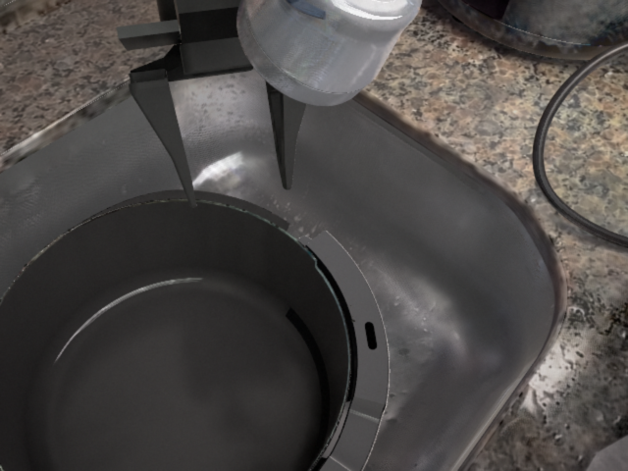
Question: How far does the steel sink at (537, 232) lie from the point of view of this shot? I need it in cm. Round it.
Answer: It's about 42 cm away.

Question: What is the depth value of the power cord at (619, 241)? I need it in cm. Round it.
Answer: I'd say 40 cm.

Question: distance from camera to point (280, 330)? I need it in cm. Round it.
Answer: Somewhere near 52 cm.

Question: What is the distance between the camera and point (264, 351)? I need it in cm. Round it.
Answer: Approximately 51 cm.

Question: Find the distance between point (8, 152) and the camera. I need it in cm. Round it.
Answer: It's roughly 41 cm from the lens.

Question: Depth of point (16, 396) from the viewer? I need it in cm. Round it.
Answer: Around 44 cm.

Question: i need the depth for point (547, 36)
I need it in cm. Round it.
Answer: About 47 cm from the camera.

